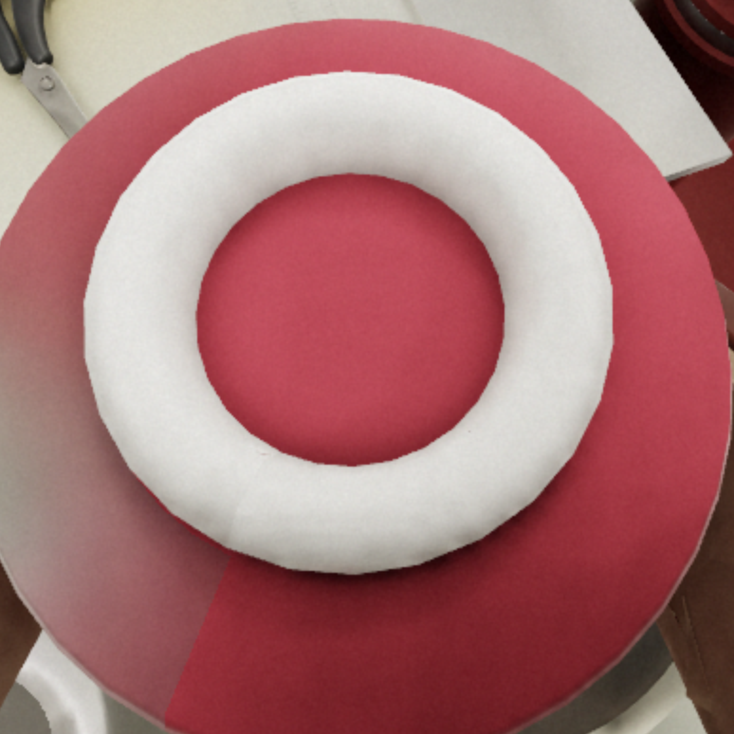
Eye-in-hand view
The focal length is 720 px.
What is the distance between the black handled scissors at [69, 120] and the surface at [729, 107], measured point to point?
A. 24.0 cm
B. 42.8 cm
C. 76.5 cm
B

Are the camera and the black handled scissors at [69, 120] separated by more than 20 cm?
A. No
B. Yes
B

Less than 30 cm from the camera: is that where the surface at [664, 25] is?
A. No
B. Yes
A

